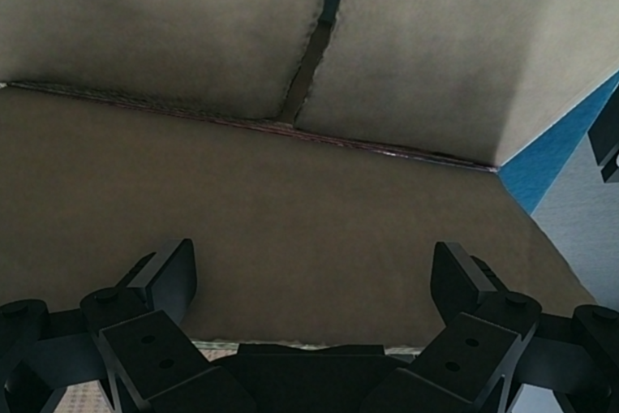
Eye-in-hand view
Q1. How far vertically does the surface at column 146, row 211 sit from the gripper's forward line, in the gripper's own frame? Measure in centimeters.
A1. up by 0.9

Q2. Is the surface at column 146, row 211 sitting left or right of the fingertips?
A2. left

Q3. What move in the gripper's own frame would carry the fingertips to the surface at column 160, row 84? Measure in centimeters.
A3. left by 8.7; up by 5.7; forward by 10.5

